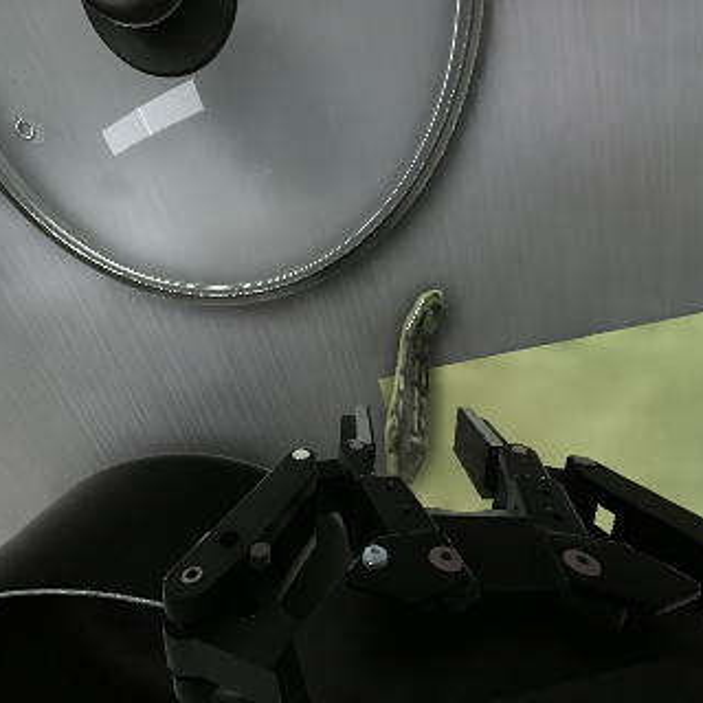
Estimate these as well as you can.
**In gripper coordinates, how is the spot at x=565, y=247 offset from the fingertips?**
Right by 80 millimetres, then up by 82 millimetres, then forward by 33 millimetres.

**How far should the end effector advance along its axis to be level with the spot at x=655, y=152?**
28 millimetres.

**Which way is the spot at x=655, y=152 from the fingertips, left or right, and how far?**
Right by 113 millimetres.

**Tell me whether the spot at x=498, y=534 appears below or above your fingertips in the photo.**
Below.

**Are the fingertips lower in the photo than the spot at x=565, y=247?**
Yes.

